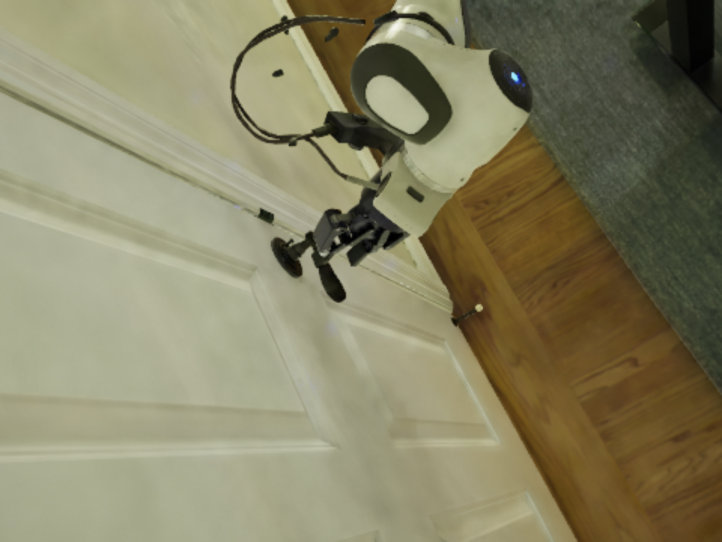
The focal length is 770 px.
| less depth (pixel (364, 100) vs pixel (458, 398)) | Pixel (364, 100) |
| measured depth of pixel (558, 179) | 187 cm |
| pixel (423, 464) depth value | 109 cm |
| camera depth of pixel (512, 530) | 129 cm |
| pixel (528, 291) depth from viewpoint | 185 cm |
